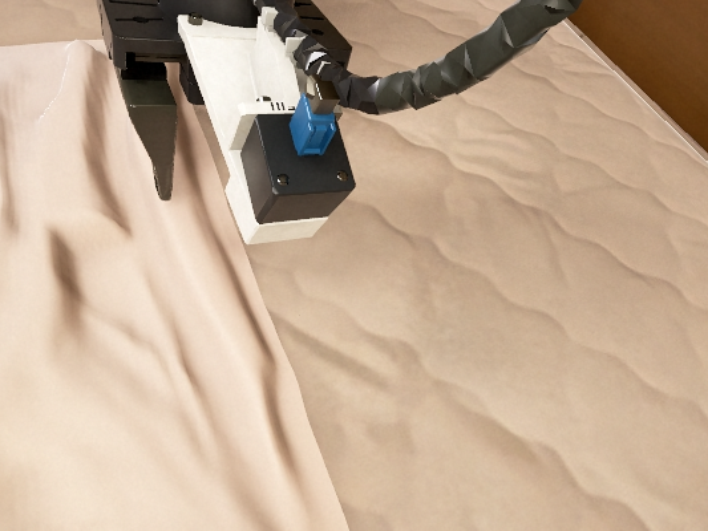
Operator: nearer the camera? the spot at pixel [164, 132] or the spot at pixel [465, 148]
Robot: spot at pixel [164, 132]
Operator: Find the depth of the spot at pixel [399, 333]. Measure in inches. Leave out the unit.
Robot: 12
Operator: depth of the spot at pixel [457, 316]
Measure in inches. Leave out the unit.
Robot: 13
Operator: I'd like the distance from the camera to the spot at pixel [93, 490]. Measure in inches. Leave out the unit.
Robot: 8
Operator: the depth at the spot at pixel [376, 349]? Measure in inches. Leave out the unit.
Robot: 12
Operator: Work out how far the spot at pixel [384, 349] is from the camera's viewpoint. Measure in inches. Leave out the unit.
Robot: 12
